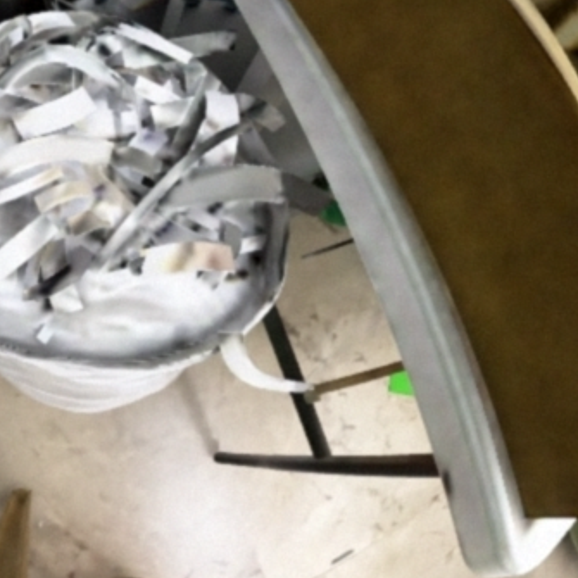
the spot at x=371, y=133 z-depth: 319 millimeters
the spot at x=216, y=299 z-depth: 374 millimeters
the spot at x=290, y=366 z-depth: 625 millimeters
